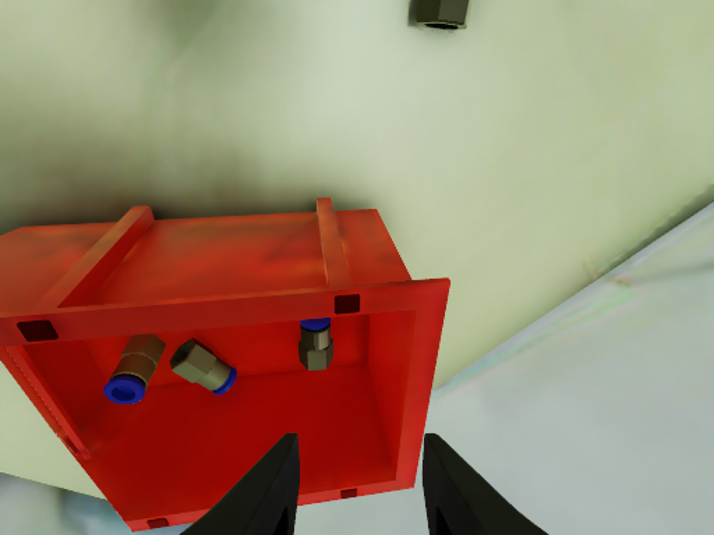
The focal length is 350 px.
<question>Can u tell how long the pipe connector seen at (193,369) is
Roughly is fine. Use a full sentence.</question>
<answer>In the real world, the longest dimension of the pipe connector seen at (193,369) is about 3 cm.</answer>
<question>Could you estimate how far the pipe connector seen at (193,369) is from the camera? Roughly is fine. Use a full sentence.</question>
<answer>The pipe connector seen at (193,369) appears at a camera distance of 17 cm.</answer>
